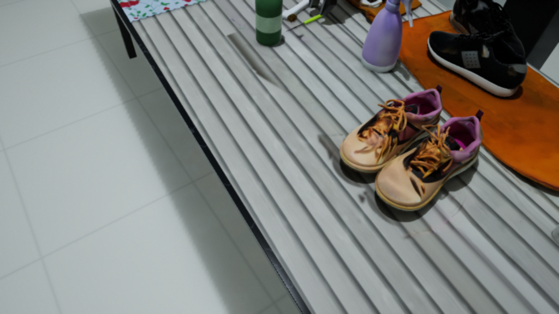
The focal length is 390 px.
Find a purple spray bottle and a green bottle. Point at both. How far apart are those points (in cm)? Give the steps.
Purple spray bottle: at (384, 24), depth ≈ 84.0 cm
Green bottle: at (269, 23), depth ≈ 91.8 cm
Offset in the image plane ≈ 24.9 cm
Depth offset = 91.8 − 84.0 = 7.8 cm
Distance = √(offset in the image plane² + depth offset²) = √(24.9² + 7.8²) = 26.1 cm
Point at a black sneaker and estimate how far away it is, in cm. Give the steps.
Location: (483, 70)
Edge pixels: (441, 31), (524, 79)
Span in pixels = √((524 − 441)² + (79 − 31)²) = 96 px
Physical span ≈ 21.4 cm
Distance = focal length × physical span / span in pixels = 390 × 21.4 / 96 = 86.9 cm
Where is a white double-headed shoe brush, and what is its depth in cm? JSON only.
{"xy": [291, 13], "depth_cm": 103.8}
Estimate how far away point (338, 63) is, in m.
0.939
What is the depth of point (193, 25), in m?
1.016
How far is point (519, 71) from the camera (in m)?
0.831
